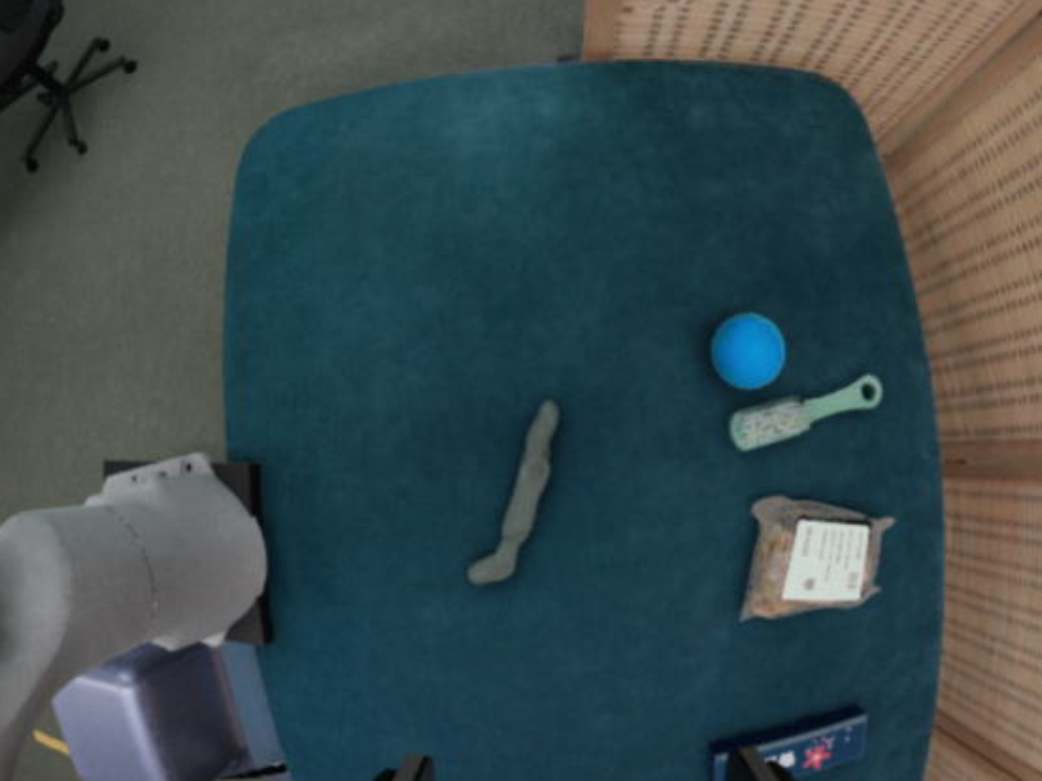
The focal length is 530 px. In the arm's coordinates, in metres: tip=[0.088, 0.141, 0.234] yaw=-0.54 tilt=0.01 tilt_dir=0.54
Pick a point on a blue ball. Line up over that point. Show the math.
Blue ball: at (748, 348)
Where the gripper would land: (560, 562)
Error right in the picture ≈ 0.144 m
Error up in the picture ≈ 0.170 m
Picture right, in the arm's axes = (cos(yaw), sin(yaw)) = (cos(-0.54), sin(-0.54)) = (0.858, -0.514)
Picture up, in the arm's axes = (-sin(yaw), cos(yaw)) = (0.514, 0.858)
Move = error right × picture right + error up × picture up = 0.144 × (0.858, -0.514) + 0.170 × (0.514, 0.858) = (0.211, 0.072) m
Goal = tip + move = (0.088, 0.141) + (0.211, 0.072) = (0.299, 0.213) m
Length of the move = √(0.211² + 0.072²) = 0.223 m
Lined up before moving (within 0.02 m)? 0.223 ≥ 0.02, so no
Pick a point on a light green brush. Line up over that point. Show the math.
Light green brush: at (767, 415)
Where the gripper would land: (560, 562)
Error right in the picture ≈ 0.176 m
Error up in the picture ≈ 0.121 m
Picture right, in the arm's axes = (cos(yaw), sin(yaw)) = (cos(-0.54), sin(-0.54)) = (0.858, -0.514)
Picture up, in the arm's axes = (-sin(yaw), cos(yaw)) = (0.514, 0.858)
Move = error right × picture right + error up × picture up = 0.176 × (0.858, -0.514) + 0.121 × (0.514, 0.858) = (0.213, 0.013) m
Goal = tip + move = (0.088, 0.141) + (0.213, 0.013) = (0.301, 0.154) m
Length of the move = √(0.213² + 0.013²) = 0.213 m
Lined up before moving (within 0.02 m)? 0.213 ≥ 0.02, so no
